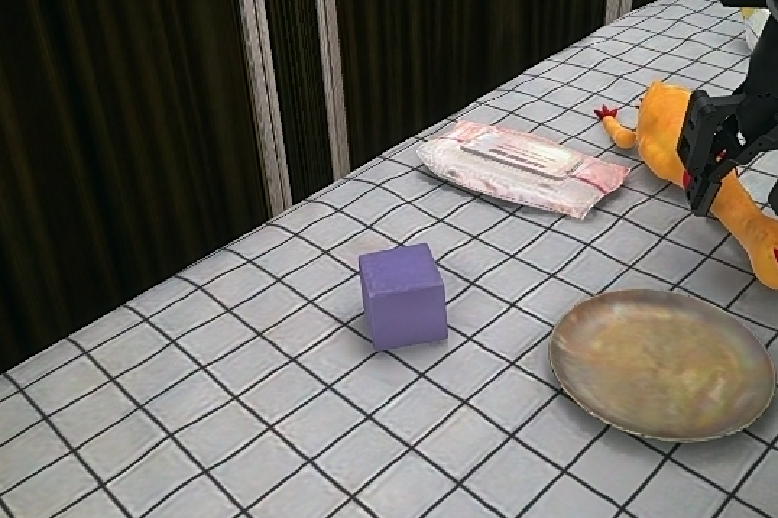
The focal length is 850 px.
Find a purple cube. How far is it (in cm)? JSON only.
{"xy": [417, 301], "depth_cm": 54.9}
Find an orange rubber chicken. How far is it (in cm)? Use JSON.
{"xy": [767, 255], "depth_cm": 57.6}
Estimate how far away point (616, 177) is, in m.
0.714
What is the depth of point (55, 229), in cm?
85.0
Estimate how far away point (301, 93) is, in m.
1.201
